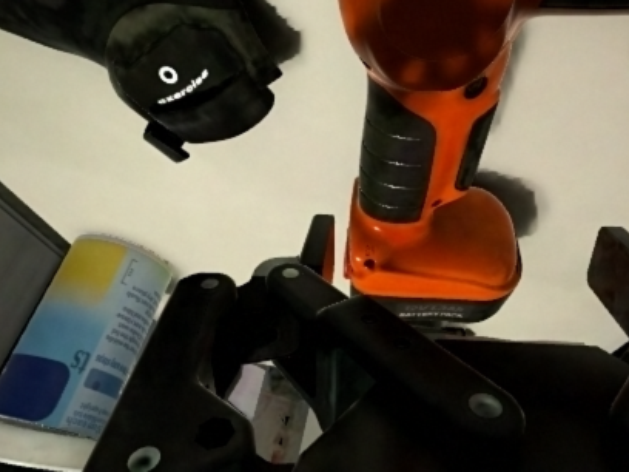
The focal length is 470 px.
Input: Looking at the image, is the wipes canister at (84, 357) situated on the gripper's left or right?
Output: The answer is left.
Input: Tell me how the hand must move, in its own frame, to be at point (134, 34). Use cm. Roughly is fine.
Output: Move 14 cm to the left, 6 cm up and 7 cm forward.
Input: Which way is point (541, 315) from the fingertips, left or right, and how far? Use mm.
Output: Approximately 134 mm to the right.
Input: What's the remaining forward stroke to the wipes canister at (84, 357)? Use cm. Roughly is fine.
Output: 17 cm from the fingertips.
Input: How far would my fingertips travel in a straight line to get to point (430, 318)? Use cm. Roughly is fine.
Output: Around 15 cm, I'd say.
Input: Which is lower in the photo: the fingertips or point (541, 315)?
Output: Point (541, 315) is lower in the photo.
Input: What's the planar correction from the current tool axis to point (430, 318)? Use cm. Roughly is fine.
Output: The alignment correction needed for point (430, 318) in the gripper's frame is 1 cm to the right and 11 cm down.
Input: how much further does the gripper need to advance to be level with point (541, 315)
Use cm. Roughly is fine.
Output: About 23 cm, forward only.
